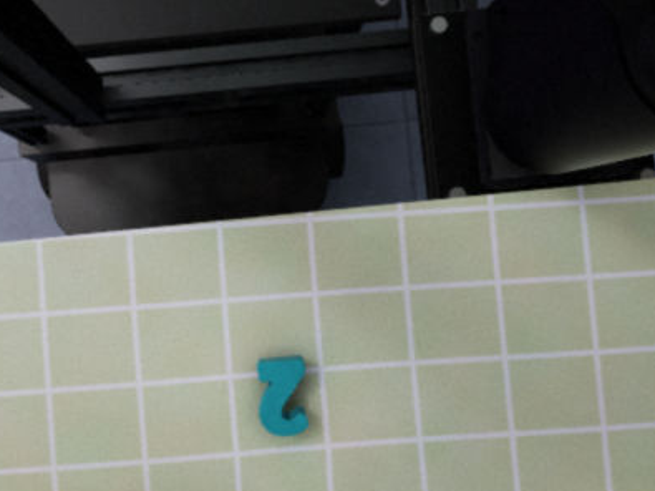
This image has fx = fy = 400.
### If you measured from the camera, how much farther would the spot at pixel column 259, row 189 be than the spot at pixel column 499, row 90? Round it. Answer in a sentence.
From the viewpoint, the spot at pixel column 259, row 189 is farther than the spot at pixel column 499, row 90 by approximately 0.54 metres.

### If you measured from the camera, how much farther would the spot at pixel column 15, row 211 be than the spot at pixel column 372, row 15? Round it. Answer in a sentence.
From the viewpoint, the spot at pixel column 15, row 211 is farther than the spot at pixel column 372, row 15 by approximately 0.58 metres.

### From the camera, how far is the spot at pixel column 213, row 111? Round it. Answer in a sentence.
The depth of the spot at pixel column 213, row 111 is 0.68 metres.

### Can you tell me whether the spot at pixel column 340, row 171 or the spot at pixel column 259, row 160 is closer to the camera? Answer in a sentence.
The nearer to the camera, of the spot at pixel column 340, row 171 and the spot at pixel column 259, row 160, is the spot at pixel column 259, row 160.

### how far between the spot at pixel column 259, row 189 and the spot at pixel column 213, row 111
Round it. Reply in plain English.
Straight-line distance, the spot at pixel column 259, row 189 to the spot at pixel column 213, row 111: 0.16 metres.

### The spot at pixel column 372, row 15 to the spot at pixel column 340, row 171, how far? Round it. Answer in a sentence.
The spot at pixel column 340, row 171 lies at a distance from the spot at pixel column 372, row 15 of about 0.61 metres.

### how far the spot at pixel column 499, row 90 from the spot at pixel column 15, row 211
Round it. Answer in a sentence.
The distance separating the spot at pixel column 499, row 90 and the spot at pixel column 15, row 211 is roughly 1.05 metres.

